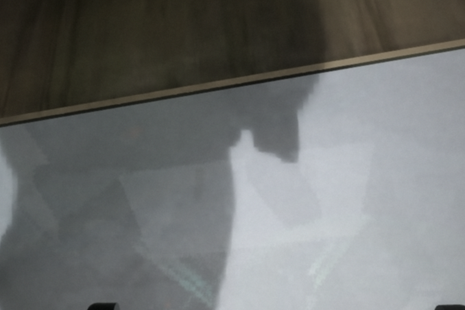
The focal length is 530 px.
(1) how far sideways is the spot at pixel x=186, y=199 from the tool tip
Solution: 34 millimeters left
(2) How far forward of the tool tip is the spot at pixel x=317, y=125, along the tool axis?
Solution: 217 millimeters
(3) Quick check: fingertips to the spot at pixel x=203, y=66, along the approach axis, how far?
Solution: 289 millimeters
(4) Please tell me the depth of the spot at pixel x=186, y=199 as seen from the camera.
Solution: 335 millimeters
